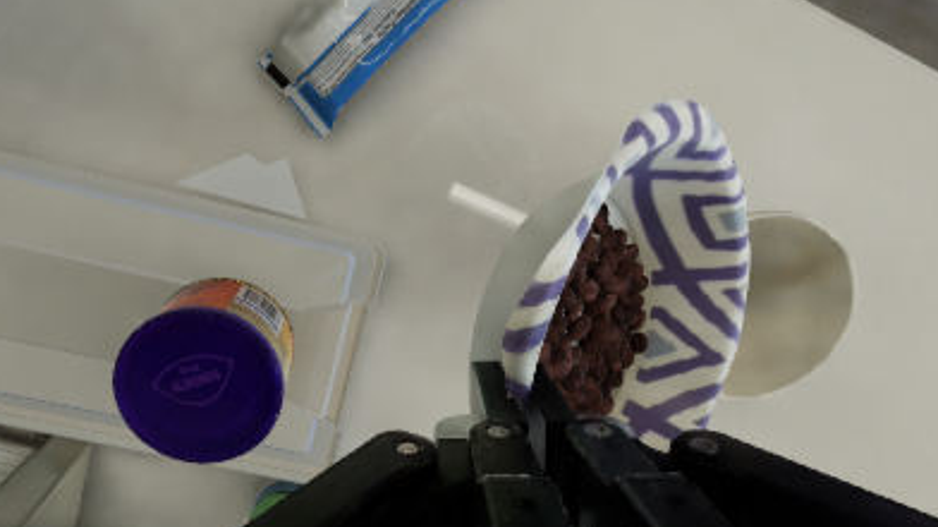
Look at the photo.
What left-right and up-down translation of the end effector aligns it with the snack bar located at (317, 65), leaving depth alone, in cm? Answer in JSON. Count left and up as positive.
Answer: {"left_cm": 6.3, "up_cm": 9.4}
In the direction the gripper is pointing, how far off is the snack bar located at (317, 65), in cm? Answer in JSON.
Answer: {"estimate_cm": 20.5}
